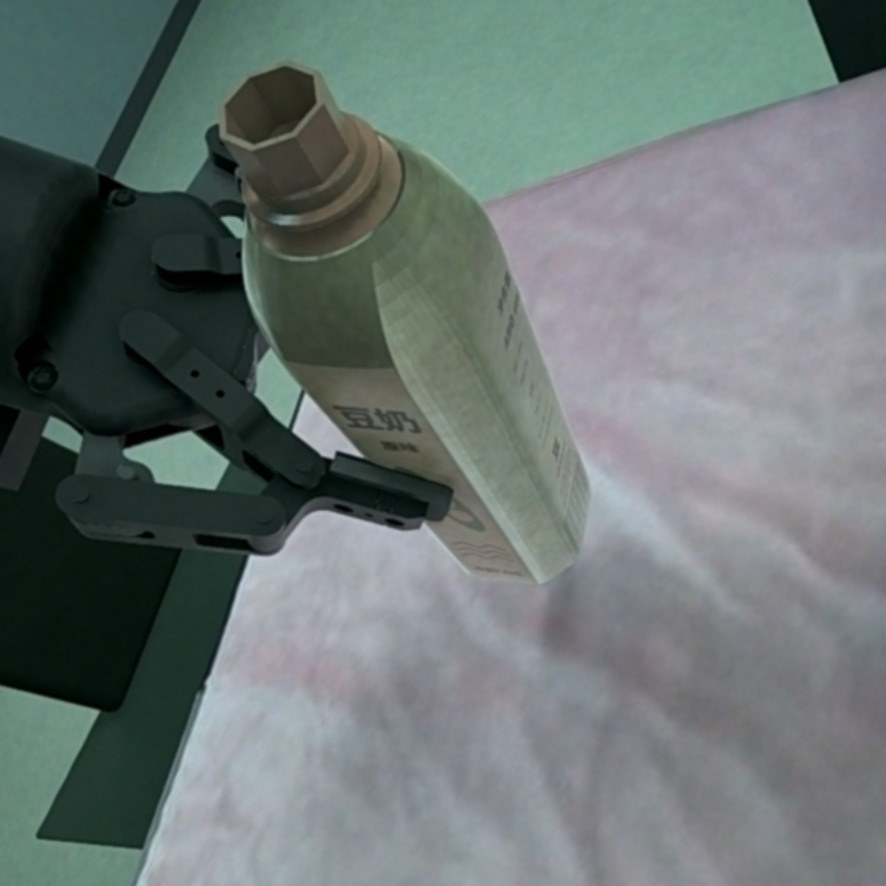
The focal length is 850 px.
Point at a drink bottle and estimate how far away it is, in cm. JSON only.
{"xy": [341, 230], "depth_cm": 18.0}
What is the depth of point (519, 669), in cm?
39.3
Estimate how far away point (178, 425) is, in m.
0.257
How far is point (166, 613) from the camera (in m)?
1.148
